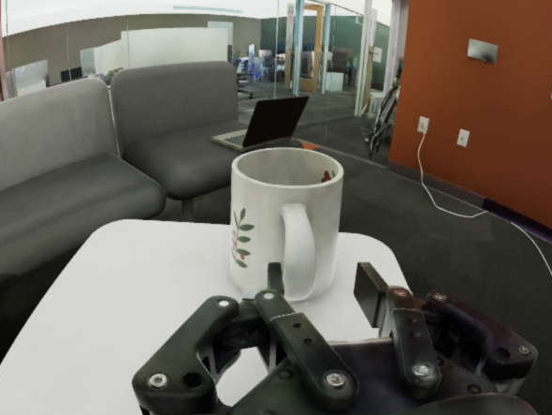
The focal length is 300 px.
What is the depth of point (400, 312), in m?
0.102
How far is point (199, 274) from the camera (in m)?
0.275
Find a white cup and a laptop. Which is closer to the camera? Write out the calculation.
White cup: pixel (307, 198), depth ≈ 20.0 cm
Laptop: pixel (265, 128), depth ≈ 109.7 cm
Depths: 20.0 < 109.7
Closer to the camera: white cup
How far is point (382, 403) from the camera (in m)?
0.070
